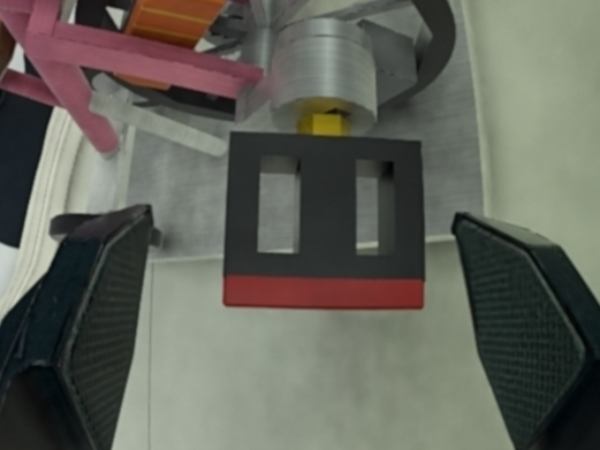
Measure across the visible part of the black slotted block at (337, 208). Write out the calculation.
Actual size ~ 4.6 cm
Edges: (225, 206), (424, 211)
Apparent size = sqrt((424 - 225)**2 + (211 - 206)**2) = 199 px
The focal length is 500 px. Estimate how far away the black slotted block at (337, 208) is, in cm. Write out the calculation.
Depth = focal length * actual size / apparent size = 500 * 4.6 / 199 = 11.6 cm
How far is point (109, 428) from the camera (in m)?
0.072
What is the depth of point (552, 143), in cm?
17.1
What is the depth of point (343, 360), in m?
0.217
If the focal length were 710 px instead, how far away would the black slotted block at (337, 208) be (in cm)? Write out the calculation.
Depth = focal length * actual size / apparent size = 710 * 4.6 / 199 = 16.4 cm
